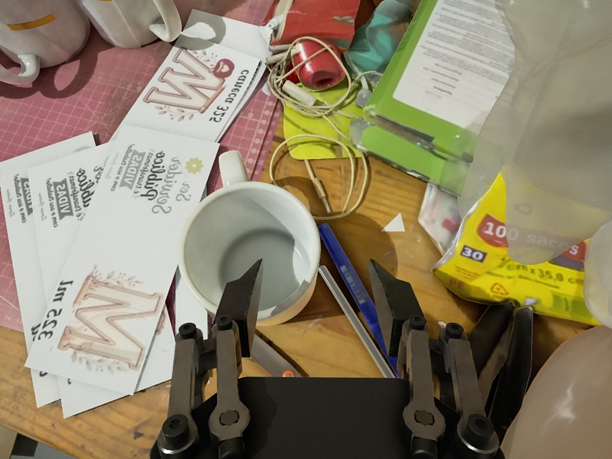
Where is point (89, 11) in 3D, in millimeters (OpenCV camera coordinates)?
(-194, -195, 334)

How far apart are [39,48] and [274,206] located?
0.28 metres

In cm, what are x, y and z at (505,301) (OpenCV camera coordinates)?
(15.5, 5.6, 28.9)

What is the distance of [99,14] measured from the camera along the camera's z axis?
0.33m

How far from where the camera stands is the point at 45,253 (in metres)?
0.31

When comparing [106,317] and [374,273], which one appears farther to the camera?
[106,317]

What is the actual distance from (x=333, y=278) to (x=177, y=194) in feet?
0.49

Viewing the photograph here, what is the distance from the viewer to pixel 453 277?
28.9cm

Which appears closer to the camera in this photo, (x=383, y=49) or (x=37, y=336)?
(x=37, y=336)

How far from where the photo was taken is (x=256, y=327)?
29.7cm

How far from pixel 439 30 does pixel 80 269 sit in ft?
1.15

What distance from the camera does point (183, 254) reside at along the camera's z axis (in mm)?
214

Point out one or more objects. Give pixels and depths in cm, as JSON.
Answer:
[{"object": "white printed sheet", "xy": [77, 340], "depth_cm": 28.5}]

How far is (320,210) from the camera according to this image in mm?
325

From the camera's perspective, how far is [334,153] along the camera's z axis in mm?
337

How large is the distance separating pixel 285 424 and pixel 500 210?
0.784 ft

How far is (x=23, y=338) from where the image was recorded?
11.62 inches

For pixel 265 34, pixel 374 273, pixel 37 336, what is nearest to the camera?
pixel 374 273
